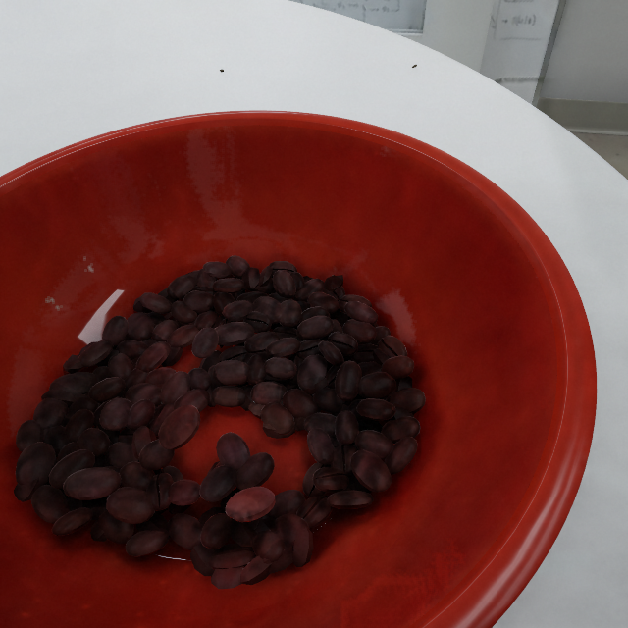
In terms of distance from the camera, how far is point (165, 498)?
4.82 inches

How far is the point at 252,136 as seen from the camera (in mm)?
164

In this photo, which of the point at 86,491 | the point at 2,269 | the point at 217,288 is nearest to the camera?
the point at 86,491

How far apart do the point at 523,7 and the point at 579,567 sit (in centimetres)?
159.9

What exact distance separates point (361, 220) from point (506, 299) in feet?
0.195

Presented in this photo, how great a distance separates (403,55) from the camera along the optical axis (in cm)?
31.9

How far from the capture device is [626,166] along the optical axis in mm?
1472

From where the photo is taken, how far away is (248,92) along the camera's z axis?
0.295 meters

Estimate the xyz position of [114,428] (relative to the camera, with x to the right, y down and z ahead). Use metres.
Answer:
(-0.054, 0.031, 0.136)

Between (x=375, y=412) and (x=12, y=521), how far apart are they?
3.56 inches

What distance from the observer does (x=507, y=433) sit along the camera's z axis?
0.102 m

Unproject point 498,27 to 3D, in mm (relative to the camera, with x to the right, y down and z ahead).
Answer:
(517, -800, 1395)

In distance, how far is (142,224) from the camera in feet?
0.555

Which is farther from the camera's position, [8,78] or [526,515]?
[8,78]

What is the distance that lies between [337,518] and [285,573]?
0.062 ft

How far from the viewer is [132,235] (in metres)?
0.169

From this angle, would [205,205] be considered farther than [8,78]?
No

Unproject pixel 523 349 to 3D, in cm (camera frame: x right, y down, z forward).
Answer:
(4.6, 0.8, 11.0)

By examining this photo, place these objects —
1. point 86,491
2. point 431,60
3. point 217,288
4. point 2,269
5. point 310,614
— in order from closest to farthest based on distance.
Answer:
point 310,614
point 86,491
point 2,269
point 217,288
point 431,60

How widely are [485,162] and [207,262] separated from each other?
144mm

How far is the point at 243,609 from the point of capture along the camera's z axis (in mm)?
105

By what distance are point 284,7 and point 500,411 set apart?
1.265 feet

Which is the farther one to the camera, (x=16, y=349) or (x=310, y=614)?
(x=16, y=349)
